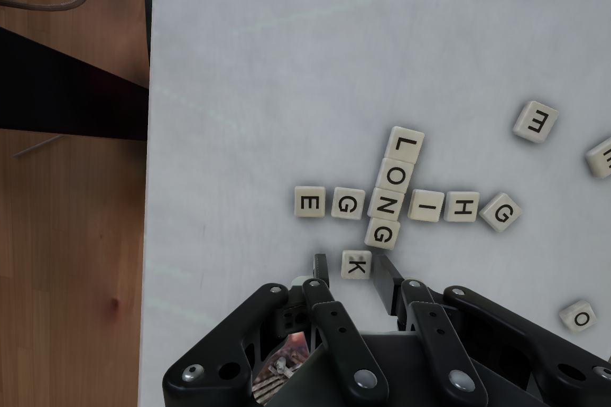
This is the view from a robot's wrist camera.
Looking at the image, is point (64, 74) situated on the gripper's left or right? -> left
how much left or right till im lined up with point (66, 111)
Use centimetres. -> left by 33.5
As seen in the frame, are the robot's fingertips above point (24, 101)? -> no
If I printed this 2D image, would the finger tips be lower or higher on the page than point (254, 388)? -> higher
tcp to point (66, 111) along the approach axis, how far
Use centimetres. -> 19.0
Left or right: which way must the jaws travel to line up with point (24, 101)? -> left
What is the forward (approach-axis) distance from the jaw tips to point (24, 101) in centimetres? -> 14.2
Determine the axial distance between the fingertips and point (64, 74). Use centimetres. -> 19.6
